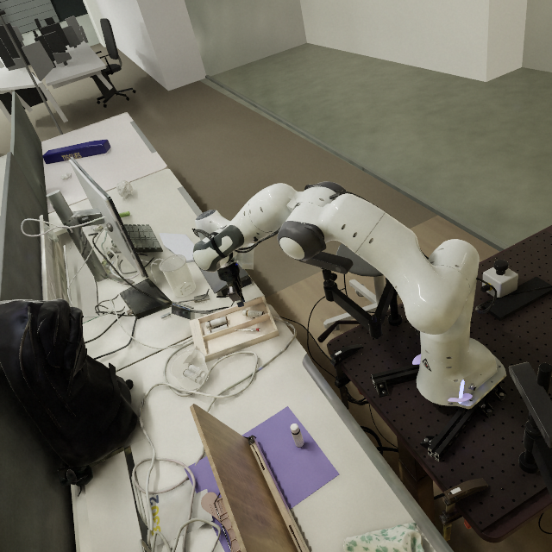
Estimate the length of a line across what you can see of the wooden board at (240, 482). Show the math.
Real size ≈ 19.5 cm
Edges: (200, 501), (269, 469)
Apparent size = √((269 - 200)² + (501 - 469)²) = 76 px
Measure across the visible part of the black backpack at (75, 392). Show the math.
Real size ≈ 48.3 cm
Edges: (28, 299), (107, 454)
Apparent size = √((107 - 28)² + (454 - 299)²) = 174 px
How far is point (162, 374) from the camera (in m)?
1.609
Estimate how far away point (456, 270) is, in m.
1.006
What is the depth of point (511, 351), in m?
1.336
